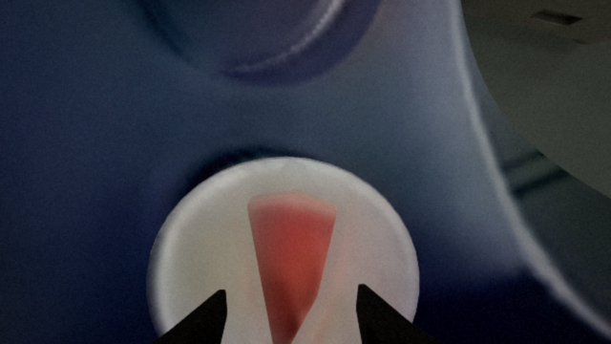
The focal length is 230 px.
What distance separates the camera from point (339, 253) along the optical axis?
0.493 ft

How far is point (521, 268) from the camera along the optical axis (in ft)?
0.45

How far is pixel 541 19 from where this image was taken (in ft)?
1.44

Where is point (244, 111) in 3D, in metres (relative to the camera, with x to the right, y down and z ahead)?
(-0.041, -0.041, 0.159)

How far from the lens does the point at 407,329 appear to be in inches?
2.68

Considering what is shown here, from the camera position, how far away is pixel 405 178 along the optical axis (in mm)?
173

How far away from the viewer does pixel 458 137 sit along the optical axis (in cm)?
16.6

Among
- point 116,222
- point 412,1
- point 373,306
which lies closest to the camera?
point 373,306

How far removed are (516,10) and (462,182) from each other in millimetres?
485

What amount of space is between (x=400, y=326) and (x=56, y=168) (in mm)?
235

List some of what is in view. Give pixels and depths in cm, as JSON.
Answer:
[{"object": "red wedge", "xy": [276, 218], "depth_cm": 12.4}]

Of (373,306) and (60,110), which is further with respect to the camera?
(60,110)

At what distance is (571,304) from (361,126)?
148mm

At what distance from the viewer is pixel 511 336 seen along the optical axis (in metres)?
0.12

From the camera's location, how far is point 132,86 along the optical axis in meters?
0.16

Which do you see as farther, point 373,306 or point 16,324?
point 16,324

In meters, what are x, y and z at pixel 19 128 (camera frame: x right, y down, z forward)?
(-0.197, -0.030, 0.161)

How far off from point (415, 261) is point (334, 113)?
0.11m
